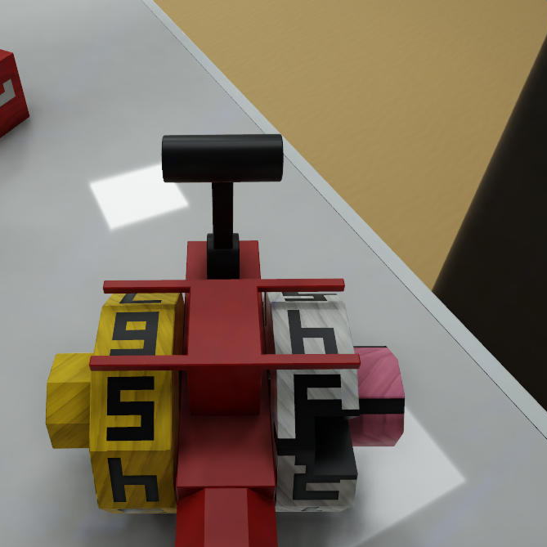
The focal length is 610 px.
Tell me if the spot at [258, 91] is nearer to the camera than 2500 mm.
Yes

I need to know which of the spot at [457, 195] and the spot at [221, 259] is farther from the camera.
spot at [457, 195]

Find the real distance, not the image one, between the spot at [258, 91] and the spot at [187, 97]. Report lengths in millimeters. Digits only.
1468

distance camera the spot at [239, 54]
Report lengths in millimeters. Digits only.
1909

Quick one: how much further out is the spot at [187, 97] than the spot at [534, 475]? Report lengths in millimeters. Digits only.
144

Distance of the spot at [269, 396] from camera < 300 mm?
Yes

